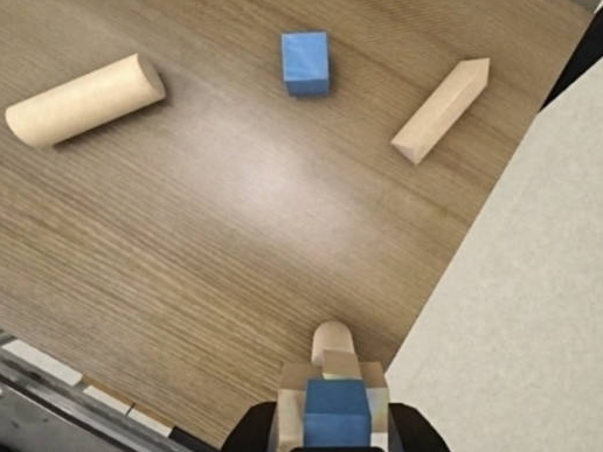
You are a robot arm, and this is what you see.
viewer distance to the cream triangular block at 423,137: 217 millimeters.
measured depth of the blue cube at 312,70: 211 millimeters.
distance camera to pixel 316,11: 239 millimeters.
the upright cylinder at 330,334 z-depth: 224 millimeters.
